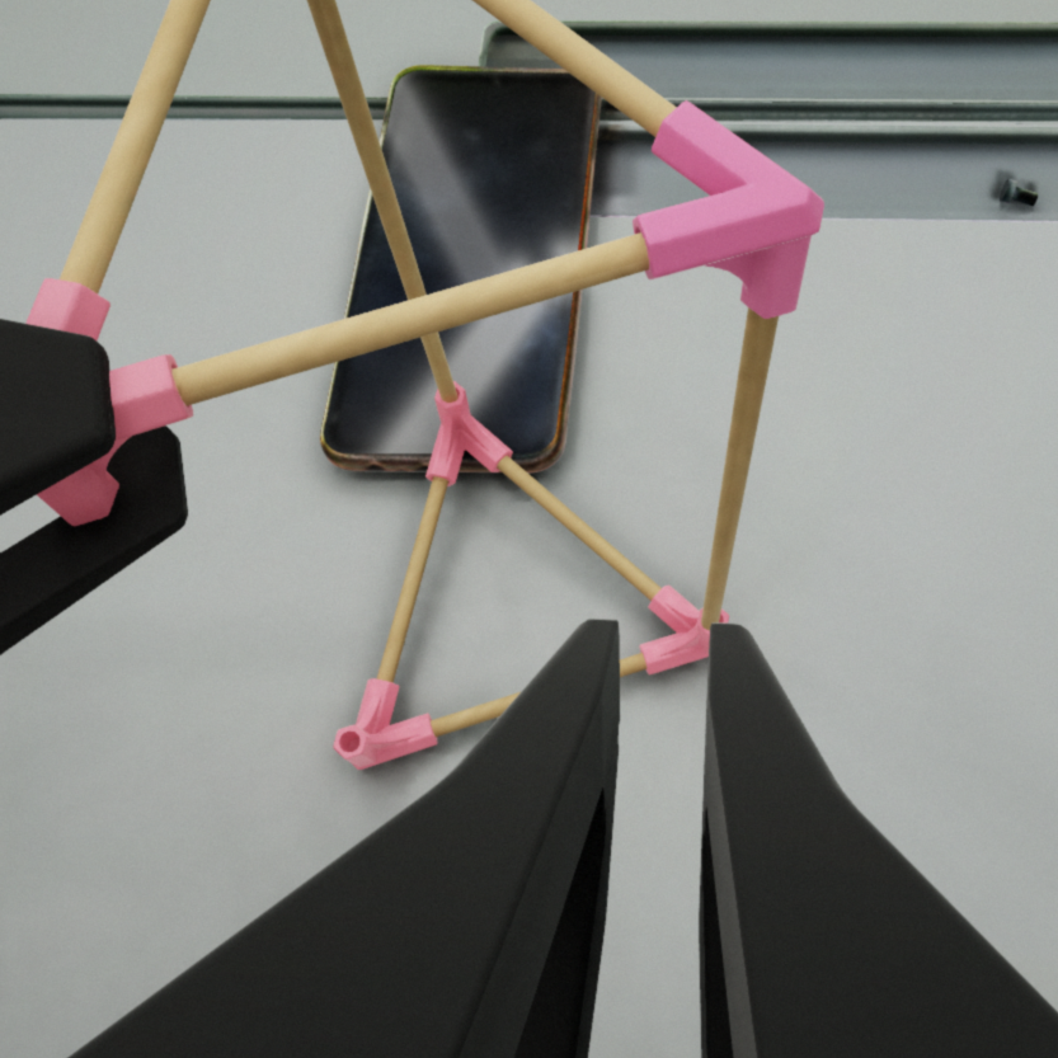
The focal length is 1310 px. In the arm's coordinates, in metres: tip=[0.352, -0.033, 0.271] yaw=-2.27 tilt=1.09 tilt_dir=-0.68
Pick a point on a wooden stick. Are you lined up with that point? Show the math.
Wooden stick: at (332, 24)
Going straight down, the gripper lands at: (702, 1016)
Gap right in the picture ≈ -0.069 m
Gap up in the picture ≈ 0.139 m
Picture right, in the arm's axes = (cos(yaw), sin(yaw)) = (cos(-2.27), sin(-2.27)) = (-0.644, -0.765)
Picture up, in the arm's axes = (-sin(yaw), cos(yaw)) = (0.765, -0.644)
Move = gap right × picture right + gap up × picture up = -0.069 × (-0.644, -0.765) + 0.139 × (0.765, -0.644) = (0.151, -0.037) m
New position = tip + move = (0.352, -0.033) + (0.151, -0.037) = (0.503, -0.070) m
Distance to move = √(0.151² + (-0.037)²) = 0.155 m
Lined up (within 0.02 m)? 0.155 ≥ 0.02, so no
